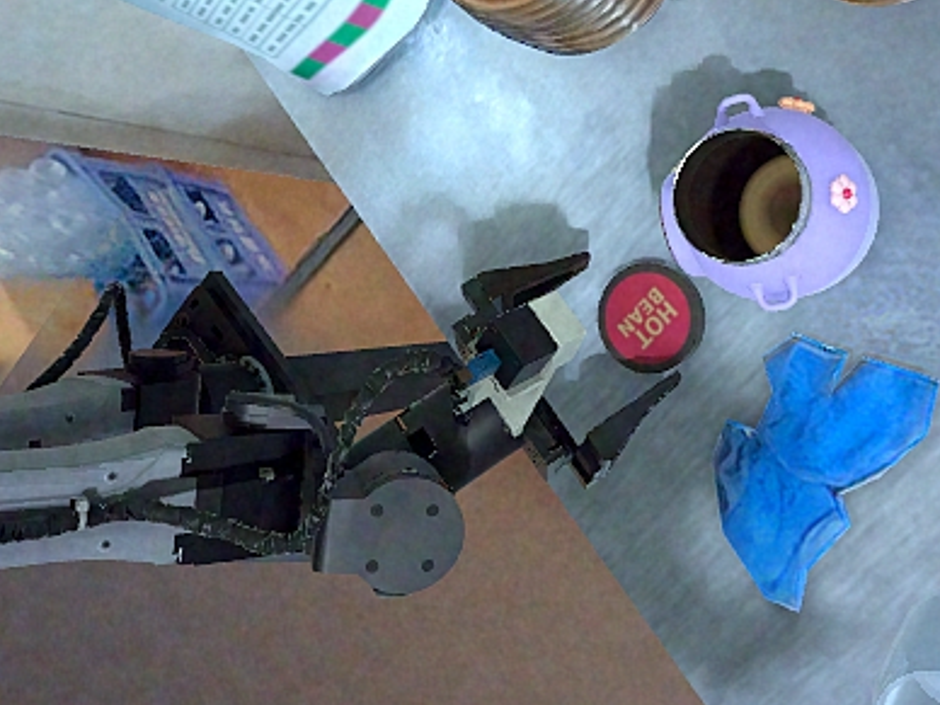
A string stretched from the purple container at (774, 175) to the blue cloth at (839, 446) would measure 16.7 cm.
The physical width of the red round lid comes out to 7.2 cm.
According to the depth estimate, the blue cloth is 57.7 cm from the camera.
